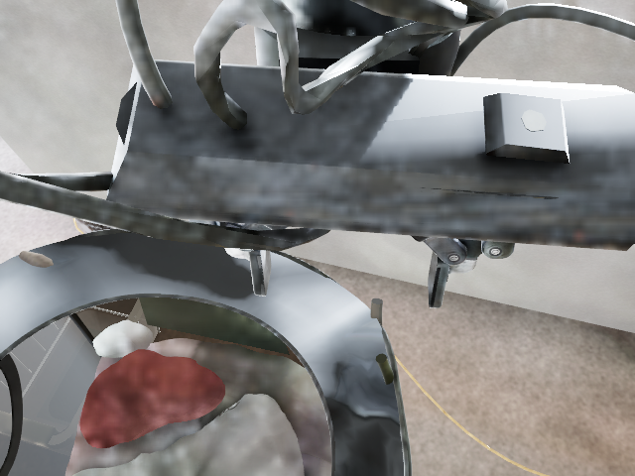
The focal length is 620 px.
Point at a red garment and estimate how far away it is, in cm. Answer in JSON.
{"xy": [154, 380], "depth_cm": 59.2}
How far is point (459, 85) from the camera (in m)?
0.16
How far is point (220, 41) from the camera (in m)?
0.10
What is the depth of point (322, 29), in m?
0.18
